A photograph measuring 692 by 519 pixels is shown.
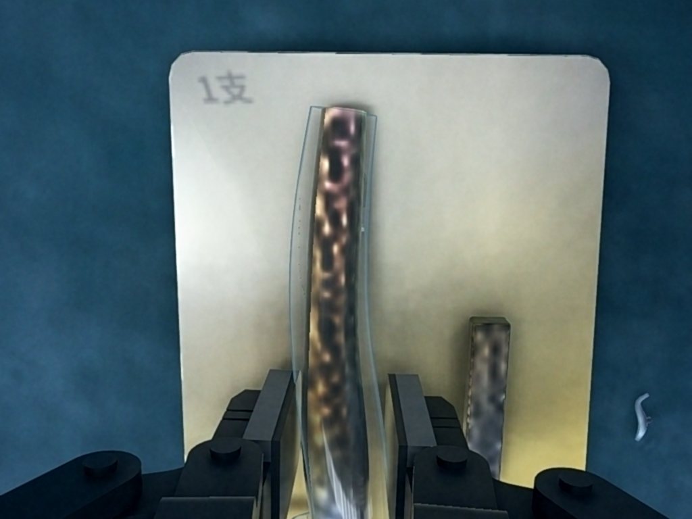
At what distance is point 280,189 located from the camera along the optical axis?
14.8cm

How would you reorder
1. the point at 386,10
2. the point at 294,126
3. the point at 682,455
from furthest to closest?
the point at 682,455
the point at 386,10
the point at 294,126

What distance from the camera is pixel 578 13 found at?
17.0cm

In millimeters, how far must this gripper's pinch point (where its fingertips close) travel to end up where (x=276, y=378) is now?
18

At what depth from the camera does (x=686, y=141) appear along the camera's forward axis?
176 millimetres

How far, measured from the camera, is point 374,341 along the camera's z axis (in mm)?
155

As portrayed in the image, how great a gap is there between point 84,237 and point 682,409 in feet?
0.553

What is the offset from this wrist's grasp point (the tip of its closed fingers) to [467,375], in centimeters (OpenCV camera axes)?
(2.8, -1.0, 0.4)

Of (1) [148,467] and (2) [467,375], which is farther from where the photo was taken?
(1) [148,467]

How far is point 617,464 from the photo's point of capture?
194mm

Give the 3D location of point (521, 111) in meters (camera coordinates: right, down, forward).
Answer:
(0.037, -0.031, 0.146)

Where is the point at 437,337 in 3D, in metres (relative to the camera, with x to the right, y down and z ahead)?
(0.021, 0.018, 0.155)

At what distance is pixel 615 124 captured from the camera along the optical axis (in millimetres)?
175

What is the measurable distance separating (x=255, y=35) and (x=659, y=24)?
0.100 m

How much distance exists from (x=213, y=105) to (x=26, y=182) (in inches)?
2.63

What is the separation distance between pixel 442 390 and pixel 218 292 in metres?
0.055

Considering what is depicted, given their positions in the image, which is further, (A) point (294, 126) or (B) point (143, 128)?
(B) point (143, 128)

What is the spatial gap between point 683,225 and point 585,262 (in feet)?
0.151

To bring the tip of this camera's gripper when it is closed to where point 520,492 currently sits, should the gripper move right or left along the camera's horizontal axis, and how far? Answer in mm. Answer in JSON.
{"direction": "right", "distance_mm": 29}

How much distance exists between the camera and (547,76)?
144mm

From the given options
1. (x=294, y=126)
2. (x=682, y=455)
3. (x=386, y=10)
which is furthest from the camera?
(x=682, y=455)

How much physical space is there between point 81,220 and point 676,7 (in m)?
0.159

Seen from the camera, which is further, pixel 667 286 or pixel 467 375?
pixel 667 286

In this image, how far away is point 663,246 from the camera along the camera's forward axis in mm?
181

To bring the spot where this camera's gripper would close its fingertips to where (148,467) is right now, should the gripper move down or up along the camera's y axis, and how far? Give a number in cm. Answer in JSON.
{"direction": "down", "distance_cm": 2.3}

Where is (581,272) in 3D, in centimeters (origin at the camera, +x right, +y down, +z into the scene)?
(5.2, 0.3, 15.3)

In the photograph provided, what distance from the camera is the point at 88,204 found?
7.10 inches
